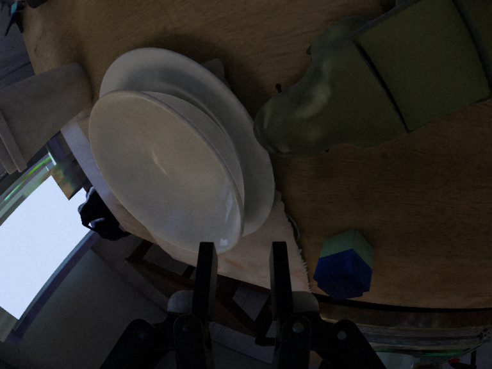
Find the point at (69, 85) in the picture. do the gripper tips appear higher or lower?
In the picture, the gripper tips appear lower than the point at (69, 85).

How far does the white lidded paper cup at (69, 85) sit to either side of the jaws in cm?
The horizontal offset in the image from the tool tip to the white lidded paper cup at (69, 85) is 17.3 centimeters left.

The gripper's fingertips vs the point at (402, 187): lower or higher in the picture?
The gripper's fingertips are lower in the picture.

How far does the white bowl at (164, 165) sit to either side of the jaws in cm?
The horizontal offset in the image from the tool tip to the white bowl at (164, 165) is 7.2 centimeters left.

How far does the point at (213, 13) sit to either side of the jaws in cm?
The horizontal offset in the image from the tool tip to the point at (213, 13) is 1.7 centimeters left.

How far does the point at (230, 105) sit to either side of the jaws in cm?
The horizontal offset in the image from the tool tip to the point at (230, 105) is 0.6 centimeters left.

